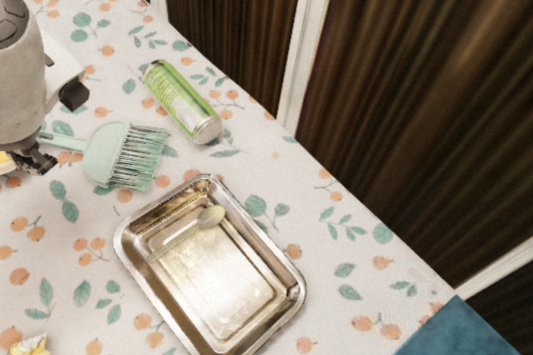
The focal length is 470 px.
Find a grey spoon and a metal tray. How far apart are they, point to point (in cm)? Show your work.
Grey spoon: pixel (204, 218), depth ≈ 69.4 cm
Metal tray: pixel (214, 289), depth ≈ 64.6 cm
Difference across the image ≈ 9.6 cm
Depth difference = 69.4 − 64.6 = 4.8 cm
Straight-line distance = √(difference across the image² + depth difference²) = √(9.6² + 4.8²) = 10.7 cm
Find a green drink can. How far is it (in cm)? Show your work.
Position in the image: (204, 116)
Edge pixels: (148, 65), (214, 137)
Apparent size = √((214 − 148)² + (137 − 65)²) = 98 px
Physical size ≈ 15.8 cm
Distance from the camera = focal length × physical size / apparent size = 470 × 15.8 / 98 = 75.8 cm
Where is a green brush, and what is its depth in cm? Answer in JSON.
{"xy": [110, 140], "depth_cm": 73.1}
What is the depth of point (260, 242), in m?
0.672
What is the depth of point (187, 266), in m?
0.658
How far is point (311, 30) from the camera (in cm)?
69.7
